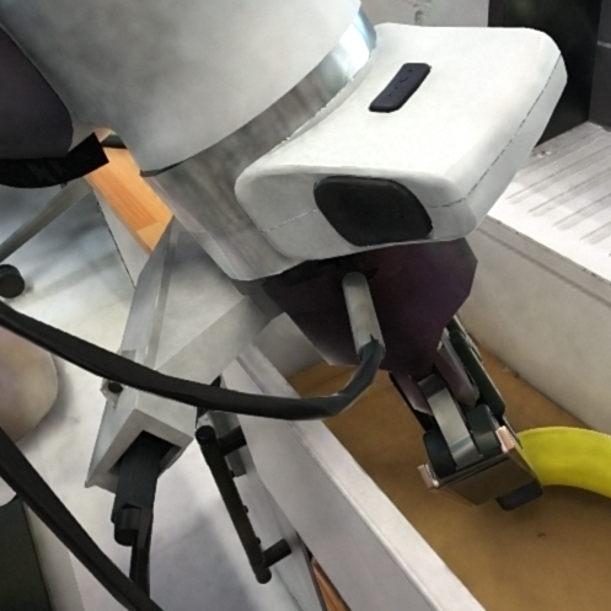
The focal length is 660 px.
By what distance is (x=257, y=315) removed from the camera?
24.0 cm

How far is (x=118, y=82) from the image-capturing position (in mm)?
184

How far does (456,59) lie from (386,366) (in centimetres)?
10.6

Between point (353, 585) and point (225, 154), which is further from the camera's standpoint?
point (353, 585)

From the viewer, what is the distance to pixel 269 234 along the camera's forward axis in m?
0.196

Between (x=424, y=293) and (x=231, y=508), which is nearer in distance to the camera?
(x=424, y=293)

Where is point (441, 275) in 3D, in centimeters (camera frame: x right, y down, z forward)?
(4.7, -1.0, 22.7)

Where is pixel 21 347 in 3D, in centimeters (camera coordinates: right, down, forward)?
(-47.9, 7.1, 111.6)

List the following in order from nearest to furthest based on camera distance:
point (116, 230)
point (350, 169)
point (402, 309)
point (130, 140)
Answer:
point (350, 169)
point (130, 140)
point (402, 309)
point (116, 230)

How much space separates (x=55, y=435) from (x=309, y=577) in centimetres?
68.3

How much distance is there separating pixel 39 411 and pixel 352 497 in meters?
0.952

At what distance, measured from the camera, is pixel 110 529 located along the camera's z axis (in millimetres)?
937

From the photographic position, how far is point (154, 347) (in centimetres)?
21.8

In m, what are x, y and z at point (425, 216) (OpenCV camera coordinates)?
(0.030, -0.022, 0.165)

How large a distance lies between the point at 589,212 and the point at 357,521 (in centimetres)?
21.3

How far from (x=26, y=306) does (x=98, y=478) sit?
1.333 metres

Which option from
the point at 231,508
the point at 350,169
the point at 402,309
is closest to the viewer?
the point at 350,169

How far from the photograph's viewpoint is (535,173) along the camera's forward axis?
39.1 centimetres

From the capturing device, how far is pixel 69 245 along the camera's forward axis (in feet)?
5.246

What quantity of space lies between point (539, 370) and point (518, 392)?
2.0cm

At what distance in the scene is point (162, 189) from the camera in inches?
8.14

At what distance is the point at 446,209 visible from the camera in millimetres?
158
